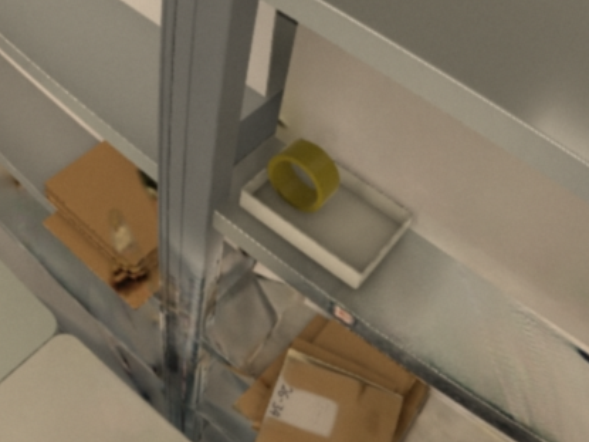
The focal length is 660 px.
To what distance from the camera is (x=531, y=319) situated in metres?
0.862

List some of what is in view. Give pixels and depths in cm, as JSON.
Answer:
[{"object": "flat carton", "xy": [307, 408], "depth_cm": 111.4}, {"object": "white bin", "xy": [361, 245], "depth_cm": 89.1}]

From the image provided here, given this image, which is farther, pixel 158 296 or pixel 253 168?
pixel 158 296

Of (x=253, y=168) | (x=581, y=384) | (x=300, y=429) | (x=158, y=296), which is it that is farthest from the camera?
(x=158, y=296)

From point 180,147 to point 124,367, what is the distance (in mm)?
1340

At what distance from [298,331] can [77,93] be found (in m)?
0.601

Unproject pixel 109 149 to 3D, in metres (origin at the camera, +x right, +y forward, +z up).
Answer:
(-0.405, 1.393, 0.148)

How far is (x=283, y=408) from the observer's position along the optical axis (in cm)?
110.9

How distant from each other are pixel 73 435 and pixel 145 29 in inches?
30.59

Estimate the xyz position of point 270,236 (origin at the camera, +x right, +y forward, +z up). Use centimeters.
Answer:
(-3.2, 88.1, -2.1)

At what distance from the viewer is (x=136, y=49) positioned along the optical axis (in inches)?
41.54

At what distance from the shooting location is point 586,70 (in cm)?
55.2

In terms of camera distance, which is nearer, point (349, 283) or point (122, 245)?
point (349, 283)

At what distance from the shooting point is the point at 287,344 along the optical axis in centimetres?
123.0

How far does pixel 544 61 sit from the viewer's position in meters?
0.547

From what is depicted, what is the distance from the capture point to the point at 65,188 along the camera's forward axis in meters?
1.315

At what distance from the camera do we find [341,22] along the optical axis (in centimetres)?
54.7

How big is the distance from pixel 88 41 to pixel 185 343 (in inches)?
23.57
